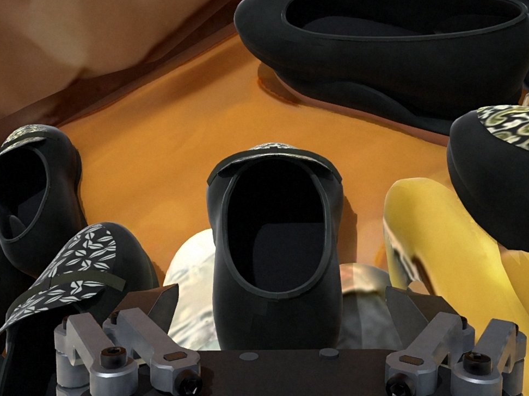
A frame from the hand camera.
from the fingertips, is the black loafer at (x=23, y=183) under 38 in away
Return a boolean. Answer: true
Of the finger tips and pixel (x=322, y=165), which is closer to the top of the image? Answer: pixel (x=322, y=165)
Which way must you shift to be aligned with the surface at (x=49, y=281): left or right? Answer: left
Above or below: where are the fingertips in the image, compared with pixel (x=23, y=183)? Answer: below
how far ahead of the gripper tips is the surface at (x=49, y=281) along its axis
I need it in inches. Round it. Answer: 3 in
